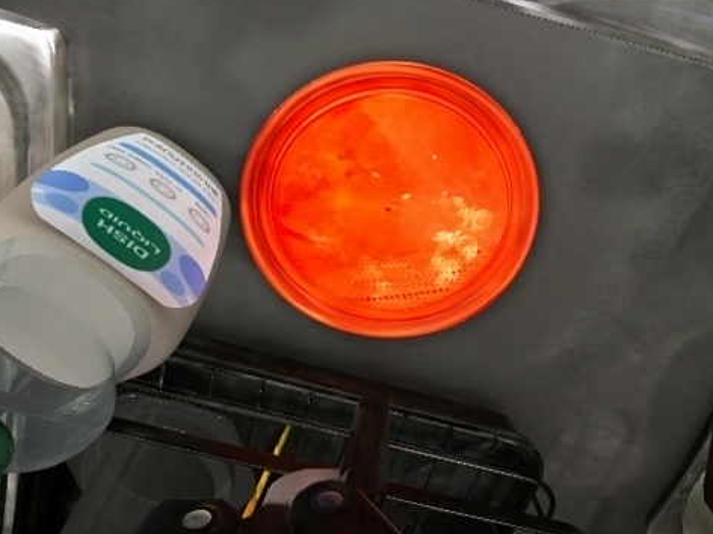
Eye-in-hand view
Q1. If you measured from the camera, would the orange plate at x=343, y=180 or the clear dish soap bottle at x=111, y=313 be closer?
A1. the clear dish soap bottle

Q2. In this image, which is closer: the black plate rack at x=419, y=500 or the black dish holder at x=257, y=367?
A2. the black plate rack

Q3. Would you say the spot at pixel x=385, y=68 sits under 19 cm away from the camera? True or false?
A3. false

Q4. I'm trying to figure out how much farther back the spot at pixel x=614, y=454 is than the spot at pixel x=180, y=448. Any idea?
A4. about 15.1 cm

